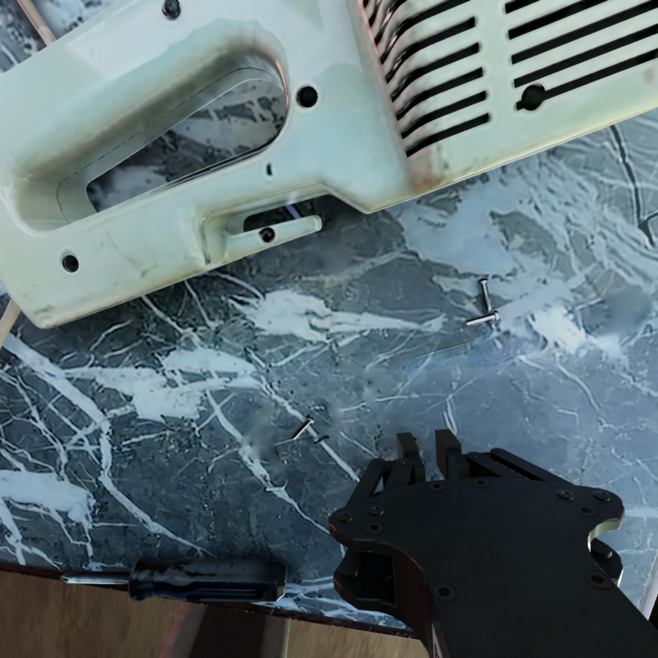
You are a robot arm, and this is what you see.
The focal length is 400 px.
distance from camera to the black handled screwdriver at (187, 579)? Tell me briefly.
0.206 metres from the camera.
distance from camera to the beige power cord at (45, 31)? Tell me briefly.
0.179 metres from the camera.
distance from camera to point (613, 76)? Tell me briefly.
0.104 metres from the camera.
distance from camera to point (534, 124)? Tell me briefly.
0.109 metres from the camera.
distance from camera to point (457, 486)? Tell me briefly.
0.137 metres from the camera.
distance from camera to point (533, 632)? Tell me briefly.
0.082 metres from the camera.
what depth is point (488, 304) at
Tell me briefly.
0.202 metres.
